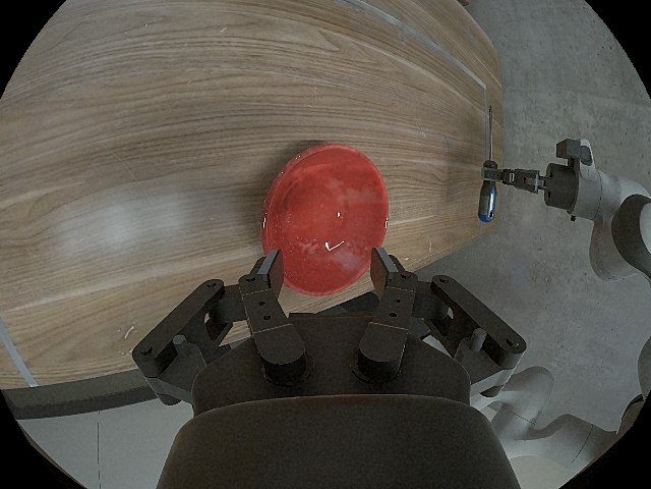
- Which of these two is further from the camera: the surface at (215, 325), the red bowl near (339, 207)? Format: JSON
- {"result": "red bowl near (339, 207)"}
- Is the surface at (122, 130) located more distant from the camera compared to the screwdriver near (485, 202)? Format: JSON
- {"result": false}
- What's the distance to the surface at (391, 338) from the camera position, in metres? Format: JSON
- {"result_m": 0.063}
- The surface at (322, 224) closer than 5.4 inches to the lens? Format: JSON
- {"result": false}
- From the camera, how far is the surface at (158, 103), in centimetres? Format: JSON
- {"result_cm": 16.5}
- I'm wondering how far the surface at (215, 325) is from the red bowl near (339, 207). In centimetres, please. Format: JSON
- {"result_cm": 23.6}
